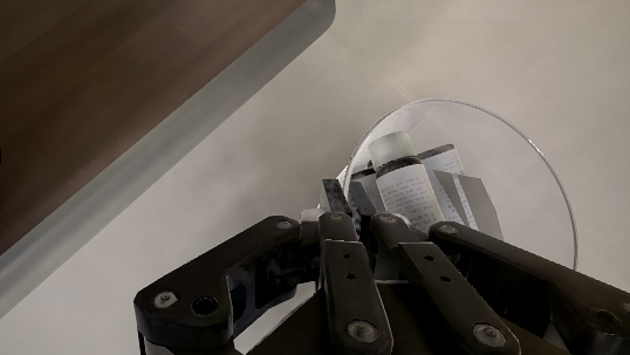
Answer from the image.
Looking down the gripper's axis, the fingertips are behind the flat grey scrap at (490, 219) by 0.6in.
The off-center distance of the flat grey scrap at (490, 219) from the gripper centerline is 3.3in right.
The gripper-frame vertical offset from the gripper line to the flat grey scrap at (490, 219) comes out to 0.7in down.
